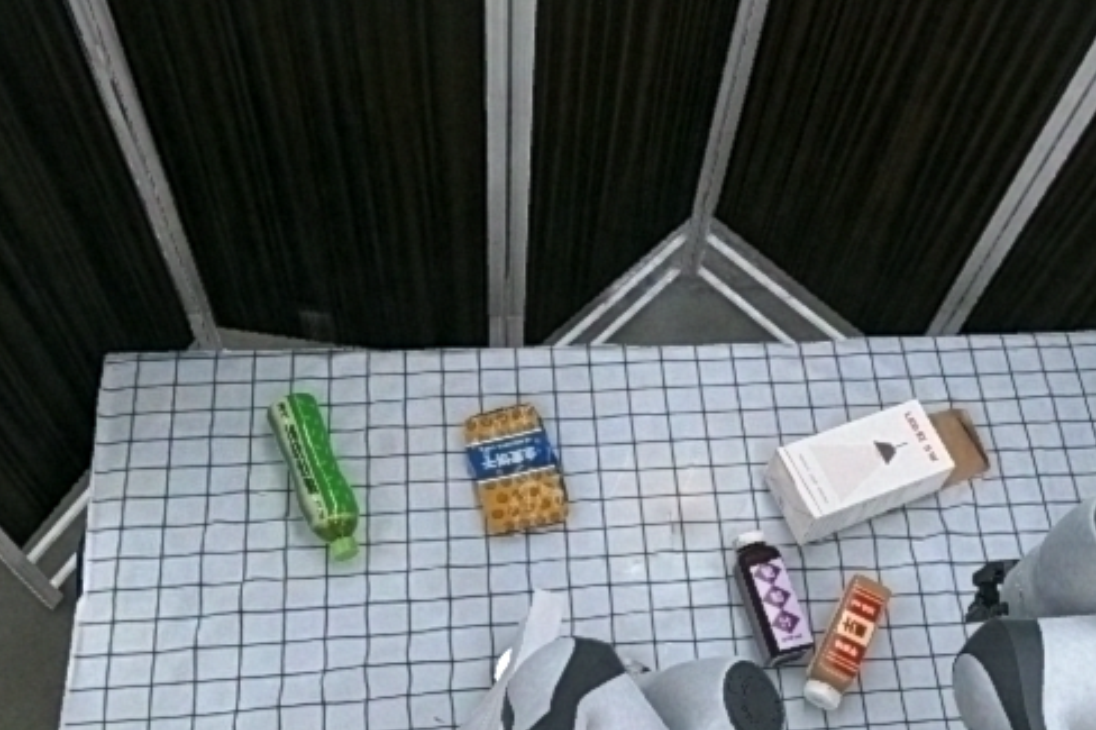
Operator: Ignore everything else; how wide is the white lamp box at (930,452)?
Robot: 12 cm
